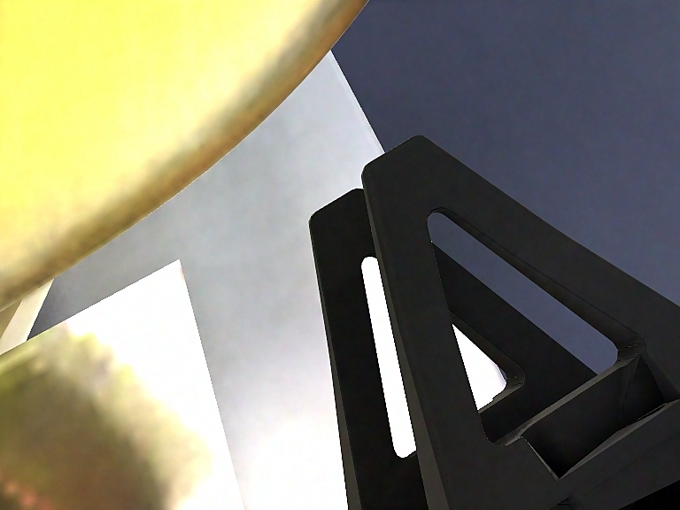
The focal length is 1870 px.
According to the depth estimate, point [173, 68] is 49.8 cm from the camera.
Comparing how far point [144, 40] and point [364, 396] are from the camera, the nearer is point [364, 396].
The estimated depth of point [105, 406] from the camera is 52.3 cm.
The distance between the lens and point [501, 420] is 43.1 cm.
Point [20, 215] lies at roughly 48.6 cm from the camera.
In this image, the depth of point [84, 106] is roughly 49.1 cm.
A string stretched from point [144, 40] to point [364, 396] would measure 12.8 cm.
